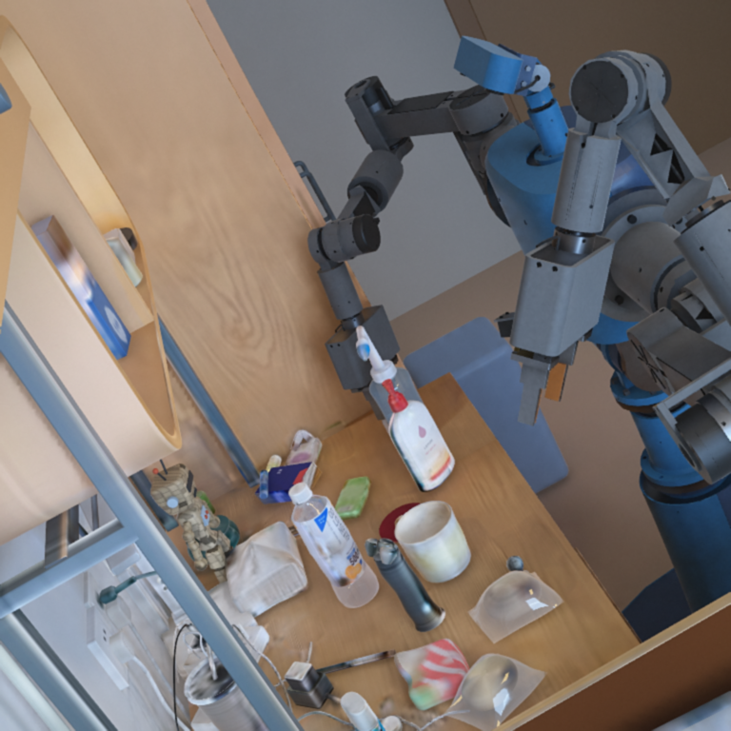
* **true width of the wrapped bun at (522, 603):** 7 centimetres
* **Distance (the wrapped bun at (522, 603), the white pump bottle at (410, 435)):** 38 centimetres
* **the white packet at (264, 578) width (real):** 12 centimetres
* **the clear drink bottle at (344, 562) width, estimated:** 6 centimetres
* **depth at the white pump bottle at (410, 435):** 188 centimetres
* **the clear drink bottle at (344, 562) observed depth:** 172 centimetres
